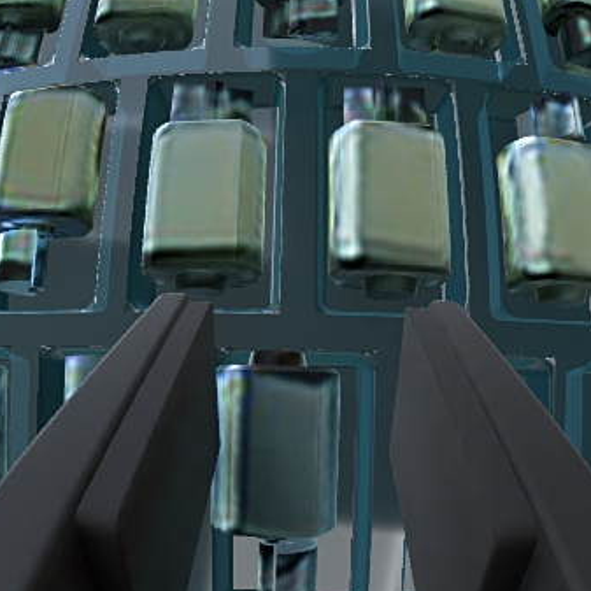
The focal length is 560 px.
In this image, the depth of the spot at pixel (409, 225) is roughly eight centimetres.
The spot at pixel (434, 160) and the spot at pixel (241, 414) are five centimetres apart.
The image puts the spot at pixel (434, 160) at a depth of nine centimetres.
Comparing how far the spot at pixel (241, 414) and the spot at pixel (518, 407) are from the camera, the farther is the spot at pixel (241, 414).
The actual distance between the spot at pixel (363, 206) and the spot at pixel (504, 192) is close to three centimetres.
